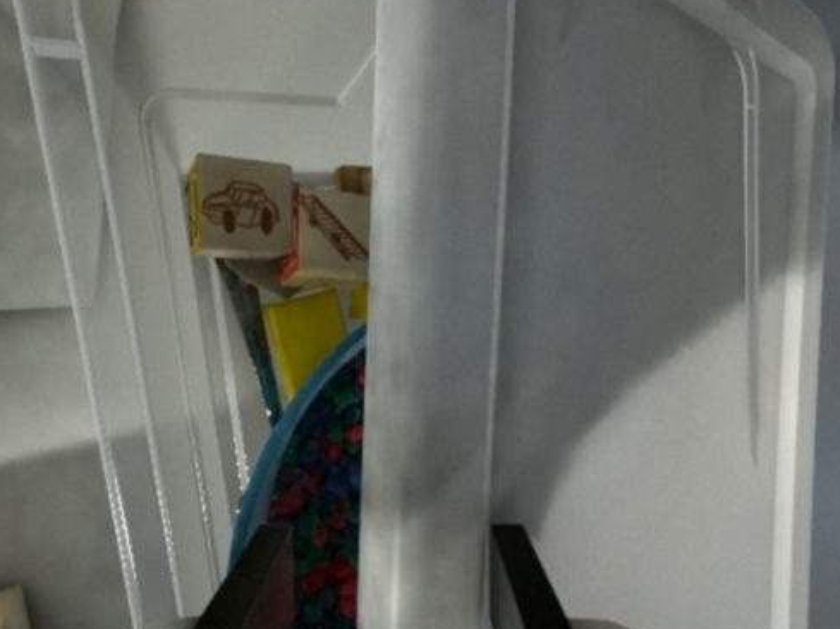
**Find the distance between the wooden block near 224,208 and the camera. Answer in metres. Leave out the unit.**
0.149

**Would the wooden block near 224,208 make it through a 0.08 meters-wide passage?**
yes

